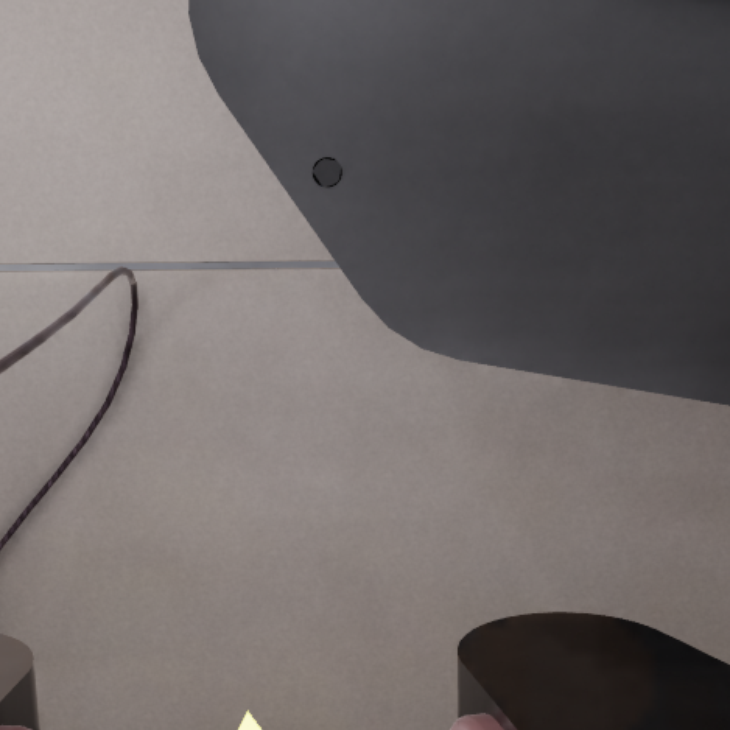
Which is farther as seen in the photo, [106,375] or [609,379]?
[106,375]

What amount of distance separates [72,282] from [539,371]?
14.10 inches

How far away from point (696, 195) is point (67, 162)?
40.5 cm

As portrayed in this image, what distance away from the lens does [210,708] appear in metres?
0.915

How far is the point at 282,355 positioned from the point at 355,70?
0.310 meters

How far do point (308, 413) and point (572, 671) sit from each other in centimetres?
76.0

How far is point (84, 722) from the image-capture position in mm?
913

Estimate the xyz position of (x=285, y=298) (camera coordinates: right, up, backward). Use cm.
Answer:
(-5.0, 4.2, -86.8)

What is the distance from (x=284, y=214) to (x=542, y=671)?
74.8 cm

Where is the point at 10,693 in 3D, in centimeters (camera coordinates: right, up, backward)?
(-3.2, -2.9, -12.1)

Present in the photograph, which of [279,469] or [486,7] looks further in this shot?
[279,469]

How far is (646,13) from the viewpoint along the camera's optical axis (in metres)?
0.594

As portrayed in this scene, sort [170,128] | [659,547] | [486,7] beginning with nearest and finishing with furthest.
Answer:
[486,7], [170,128], [659,547]

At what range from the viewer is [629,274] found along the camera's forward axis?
24.14 inches

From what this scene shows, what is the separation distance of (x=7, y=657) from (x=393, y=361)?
75.2 centimetres

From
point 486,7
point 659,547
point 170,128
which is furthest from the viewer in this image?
point 659,547

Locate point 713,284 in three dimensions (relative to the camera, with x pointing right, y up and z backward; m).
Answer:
(0.151, 0.035, -0.616)

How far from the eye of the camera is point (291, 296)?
0.868m

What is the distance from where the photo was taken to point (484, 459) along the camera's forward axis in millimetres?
893

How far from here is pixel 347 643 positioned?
911mm

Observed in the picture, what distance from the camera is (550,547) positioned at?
906mm

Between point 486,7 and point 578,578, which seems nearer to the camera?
point 486,7

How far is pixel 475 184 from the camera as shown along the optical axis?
603 millimetres
